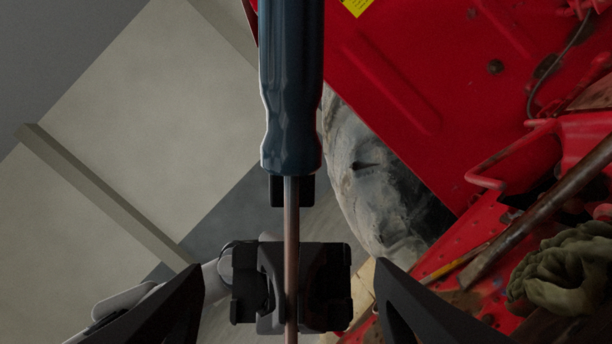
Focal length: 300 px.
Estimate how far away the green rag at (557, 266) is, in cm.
25.2
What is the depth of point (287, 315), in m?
0.170
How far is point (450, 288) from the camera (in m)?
0.448
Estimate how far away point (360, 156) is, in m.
0.673
